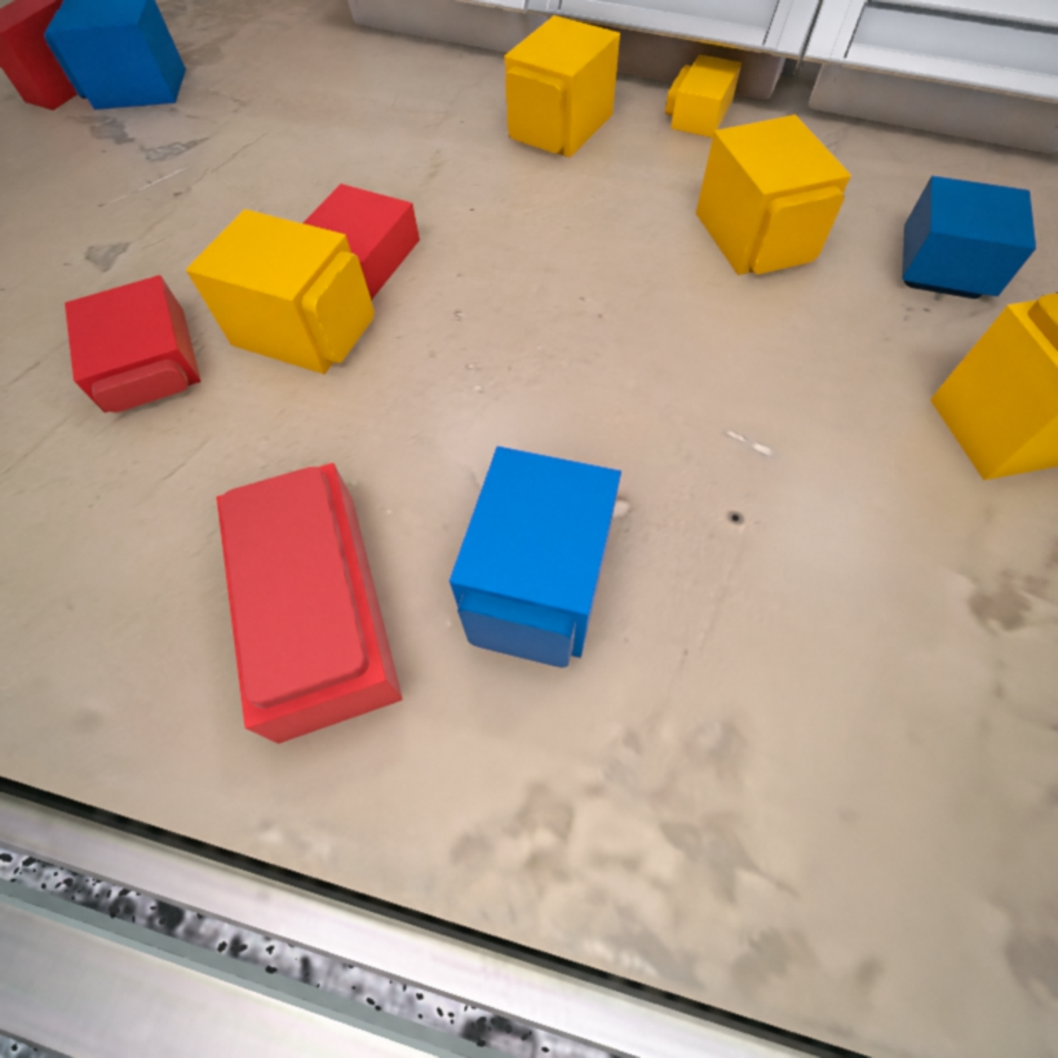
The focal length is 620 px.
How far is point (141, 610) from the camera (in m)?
0.171
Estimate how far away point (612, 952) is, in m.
0.131
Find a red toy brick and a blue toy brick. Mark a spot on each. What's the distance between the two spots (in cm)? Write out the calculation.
Red toy brick: at (321, 626), depth ≈ 14.2 cm
Blue toy brick: at (985, 232), depth ≈ 20.2 cm
Gap across the image ≈ 23.0 cm
Depth gap = 20.2 - 14.2 = 6.0 cm
Total distance = sqrt(gap across the image^2 + depth gap^2) = sqrt(23.0^2 + 6.0^2) = 23.8 cm
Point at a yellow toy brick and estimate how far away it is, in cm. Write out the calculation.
Position in the image: (779, 197)
Edge pixels: (695, 210), (849, 180)
Size in pixels = sqrt((849 - 695)^2 + (210 - 180)^2) = 157 px
Real size ≈ 5.6 cm
Distance from the camera = focal length * real size / size in pixels = 620 * 5.6 / 157 = 22.1 cm
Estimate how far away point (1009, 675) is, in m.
0.156
